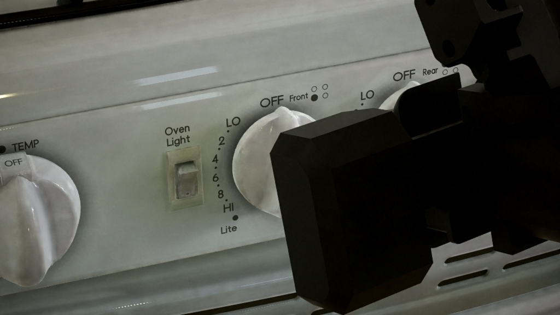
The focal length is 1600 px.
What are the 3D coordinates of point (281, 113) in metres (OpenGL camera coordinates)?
(0.001, 0.021, -0.761)

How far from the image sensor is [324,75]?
2.553ft

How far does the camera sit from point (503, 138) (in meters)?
0.54

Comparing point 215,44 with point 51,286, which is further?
point 51,286

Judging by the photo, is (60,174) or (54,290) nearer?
(60,174)

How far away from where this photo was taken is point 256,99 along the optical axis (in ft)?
2.52

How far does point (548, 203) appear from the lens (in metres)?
0.52

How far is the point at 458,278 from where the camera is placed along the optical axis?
90.3 centimetres

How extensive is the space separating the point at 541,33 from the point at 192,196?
11.31 inches

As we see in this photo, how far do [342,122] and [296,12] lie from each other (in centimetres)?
23.9

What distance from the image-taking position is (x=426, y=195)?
54.3cm

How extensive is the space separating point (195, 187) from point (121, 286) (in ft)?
0.26

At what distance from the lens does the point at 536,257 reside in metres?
0.92

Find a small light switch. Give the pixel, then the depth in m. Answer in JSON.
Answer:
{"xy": [185, 174], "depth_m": 0.763}

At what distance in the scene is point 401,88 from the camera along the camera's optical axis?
0.80 m

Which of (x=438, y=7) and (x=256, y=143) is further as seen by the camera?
(x=256, y=143)

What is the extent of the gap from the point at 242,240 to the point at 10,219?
0.441 ft

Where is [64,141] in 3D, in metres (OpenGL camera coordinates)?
(-0.099, 0.007, -0.739)
